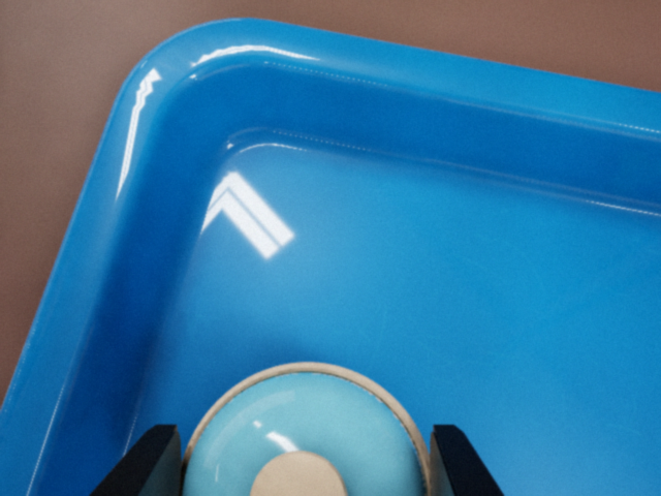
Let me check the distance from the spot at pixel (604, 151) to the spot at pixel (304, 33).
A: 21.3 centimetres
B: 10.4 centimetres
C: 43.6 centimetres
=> B
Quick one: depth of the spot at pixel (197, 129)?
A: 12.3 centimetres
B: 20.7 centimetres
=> B
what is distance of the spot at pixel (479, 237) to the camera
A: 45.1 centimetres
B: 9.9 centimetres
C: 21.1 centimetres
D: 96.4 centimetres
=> C
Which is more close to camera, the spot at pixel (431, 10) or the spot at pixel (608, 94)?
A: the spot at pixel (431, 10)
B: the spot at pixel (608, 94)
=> B
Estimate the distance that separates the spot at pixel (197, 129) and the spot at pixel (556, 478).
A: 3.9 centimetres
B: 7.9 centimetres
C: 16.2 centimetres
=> C
